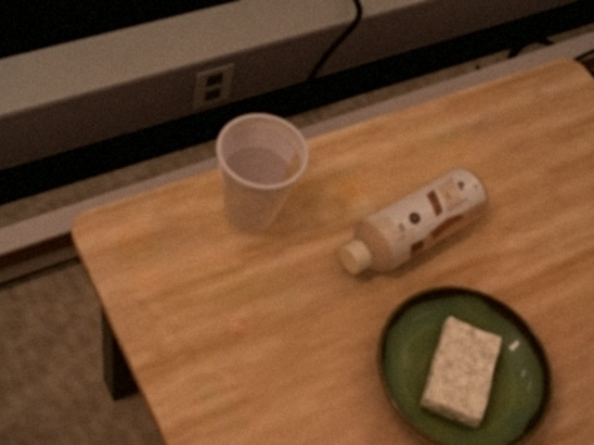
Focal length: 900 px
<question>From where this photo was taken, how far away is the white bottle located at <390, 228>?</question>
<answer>105.2 cm</answer>
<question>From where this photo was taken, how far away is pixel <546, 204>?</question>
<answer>119.7 cm</answer>
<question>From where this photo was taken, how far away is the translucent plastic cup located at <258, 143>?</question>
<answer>106.5 cm</answer>
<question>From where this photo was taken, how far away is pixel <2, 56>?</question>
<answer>146.6 cm</answer>
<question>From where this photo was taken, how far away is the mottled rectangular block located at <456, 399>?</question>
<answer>97.0 cm</answer>
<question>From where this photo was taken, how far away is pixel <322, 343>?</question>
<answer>103.3 cm</answer>
